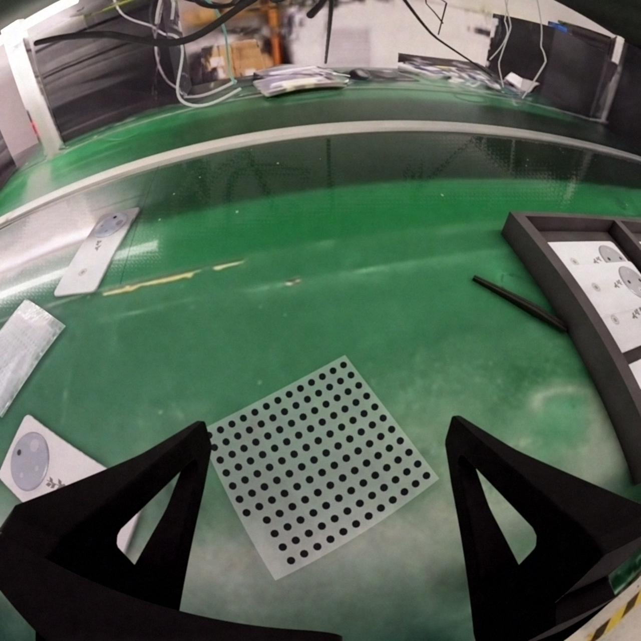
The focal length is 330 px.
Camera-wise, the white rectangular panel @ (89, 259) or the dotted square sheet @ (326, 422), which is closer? the dotted square sheet
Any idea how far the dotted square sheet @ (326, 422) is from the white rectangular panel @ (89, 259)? 34.4 cm
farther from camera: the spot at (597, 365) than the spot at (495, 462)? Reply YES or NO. YES
